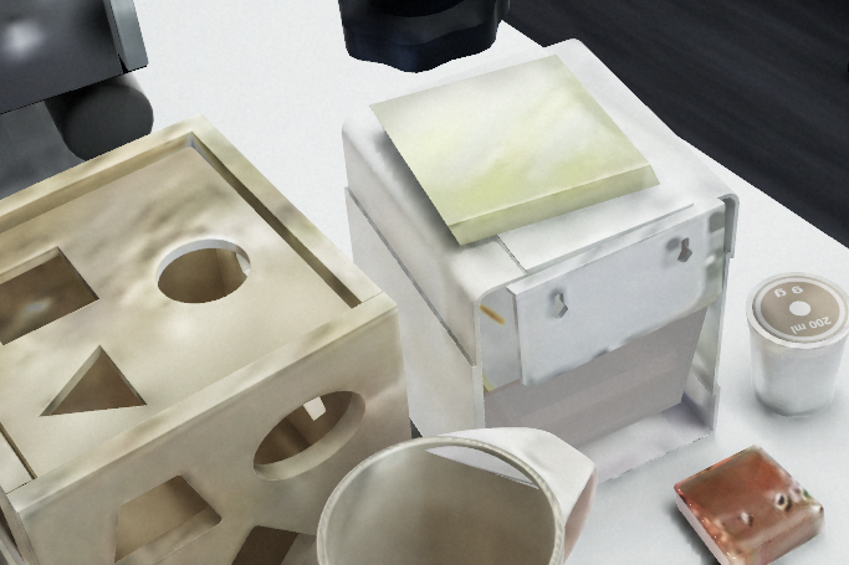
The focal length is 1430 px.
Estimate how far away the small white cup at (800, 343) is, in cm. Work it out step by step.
Real size ≈ 6.4 cm
Edge pixels: (800, 271), (800, 417)
Size in the image = 417 - 271 = 146 px
Distance from the camera = focal length · real size / size in the image = 1430 · 6.4 / 146 = 62.7 cm
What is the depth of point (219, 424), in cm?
47.1
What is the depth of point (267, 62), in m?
0.847
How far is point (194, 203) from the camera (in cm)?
54.6
